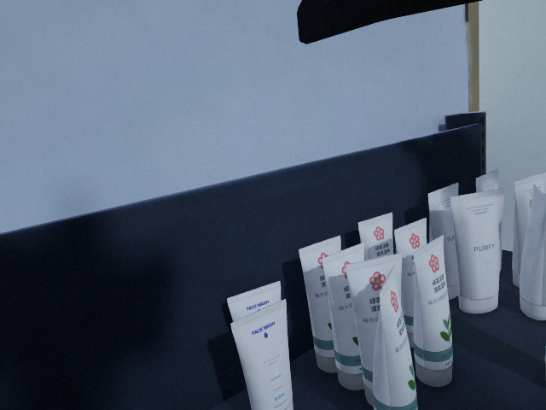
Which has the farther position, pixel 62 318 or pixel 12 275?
pixel 62 318

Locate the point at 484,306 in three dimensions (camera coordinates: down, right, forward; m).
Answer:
(0.137, 0.285, 0.539)

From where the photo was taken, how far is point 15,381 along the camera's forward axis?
313 mm

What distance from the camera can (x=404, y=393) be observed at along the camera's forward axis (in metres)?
0.338

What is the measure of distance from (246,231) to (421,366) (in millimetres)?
233

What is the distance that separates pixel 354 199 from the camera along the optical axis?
0.530 m

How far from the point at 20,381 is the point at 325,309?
0.287 meters

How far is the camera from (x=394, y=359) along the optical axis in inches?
12.91

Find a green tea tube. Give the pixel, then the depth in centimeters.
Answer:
(435,358), 40.8 centimeters

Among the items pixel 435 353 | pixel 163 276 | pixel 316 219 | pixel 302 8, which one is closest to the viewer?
pixel 302 8

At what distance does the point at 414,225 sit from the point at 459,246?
105mm

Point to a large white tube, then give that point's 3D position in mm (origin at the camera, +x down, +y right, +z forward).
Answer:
(487, 216), at (15, 282, 524)

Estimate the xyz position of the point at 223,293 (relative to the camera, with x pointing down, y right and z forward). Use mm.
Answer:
(93, -53, 421)

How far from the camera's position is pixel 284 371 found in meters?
0.383

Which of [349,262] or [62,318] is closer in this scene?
[62,318]

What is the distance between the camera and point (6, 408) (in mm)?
311

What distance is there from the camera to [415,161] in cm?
60.4

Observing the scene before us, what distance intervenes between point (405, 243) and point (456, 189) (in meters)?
0.189

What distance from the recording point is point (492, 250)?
527 millimetres
